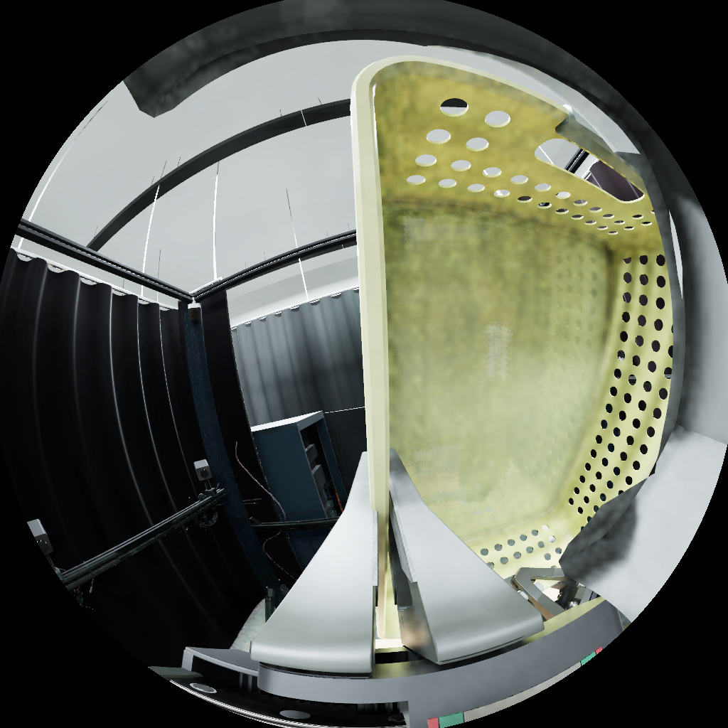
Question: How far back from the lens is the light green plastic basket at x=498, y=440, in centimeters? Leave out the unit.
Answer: 15.4

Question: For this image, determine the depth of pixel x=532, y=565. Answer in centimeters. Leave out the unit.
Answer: 14.5

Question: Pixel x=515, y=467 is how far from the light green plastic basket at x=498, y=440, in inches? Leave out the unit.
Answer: 1.6

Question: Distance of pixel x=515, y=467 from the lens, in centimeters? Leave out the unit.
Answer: 16.5

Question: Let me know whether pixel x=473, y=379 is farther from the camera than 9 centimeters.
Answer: Yes.

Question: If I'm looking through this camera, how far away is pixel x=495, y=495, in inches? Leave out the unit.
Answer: 6.8

